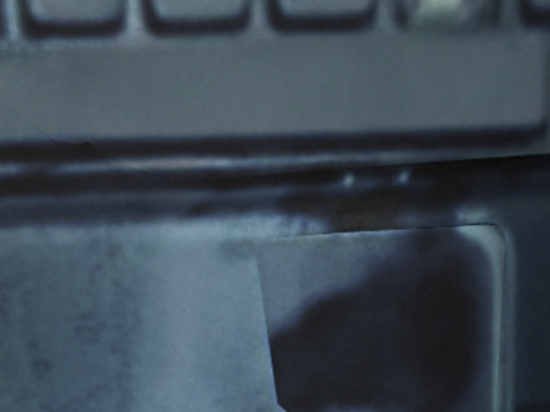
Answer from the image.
1. Check: the spot at pixel 5,103 nearer than 6 centimetres to camera?
no
2. Check: the spot at pixel 105,270 nearer than 20 centimetres to camera?
yes
3. Check: the spot at pixel 325,92 nearer than 10 centimetres to camera?
no
4. Check: the spot at pixel 380,94 nearer than 10 centimetres to camera?
no
5. Check: the spot at pixel 236,151 nearer than 20 centimetres to camera?
yes
6. Check: the spot at pixel 242,357 nearer than 8 centimetres to camera?
no
7. The spot at pixel 105,270 and the spot at pixel 236,151: distance in centimeters? Digits only.
3.0
